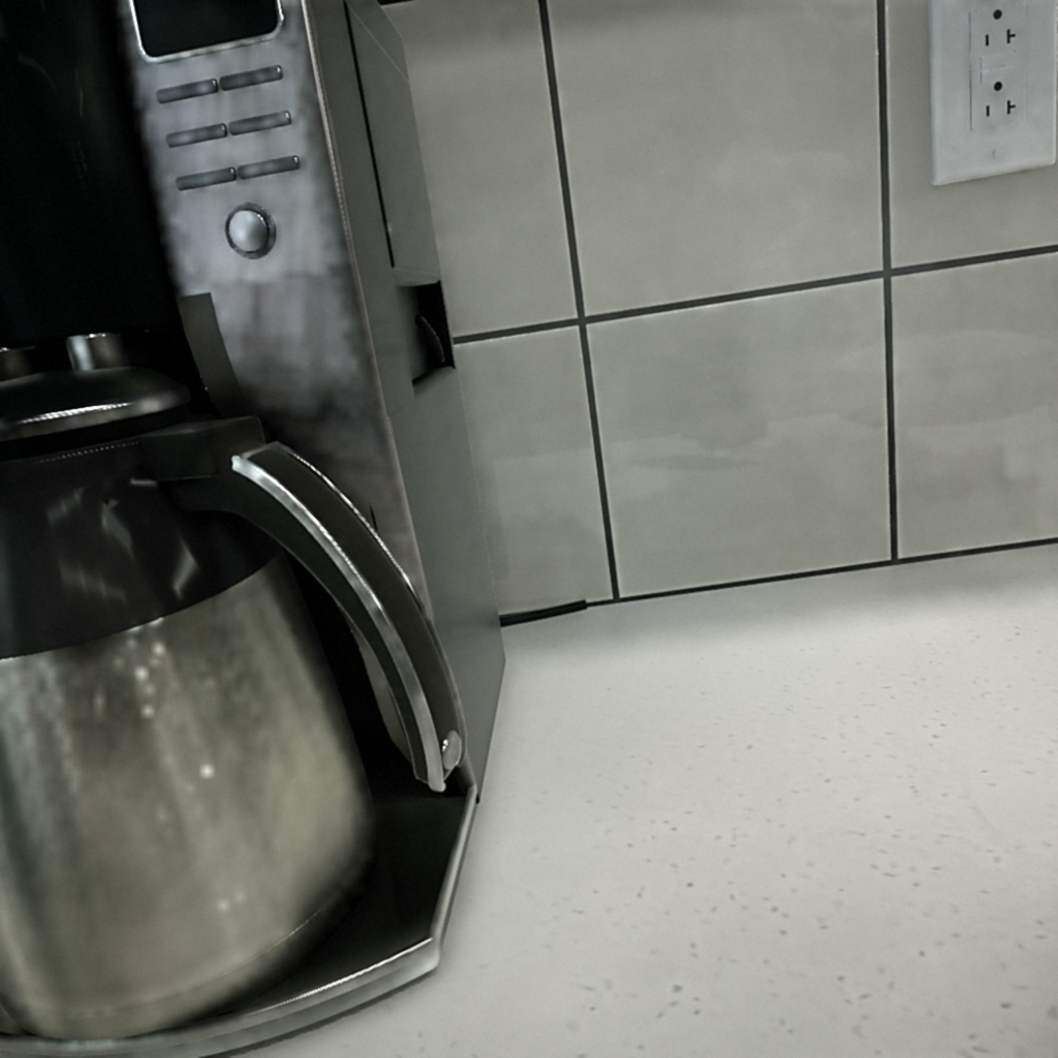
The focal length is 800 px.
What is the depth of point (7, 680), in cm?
23.3
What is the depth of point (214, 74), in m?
0.26
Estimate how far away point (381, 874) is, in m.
0.32
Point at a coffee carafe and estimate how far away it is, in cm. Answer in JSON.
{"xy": [174, 693], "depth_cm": 24.6}
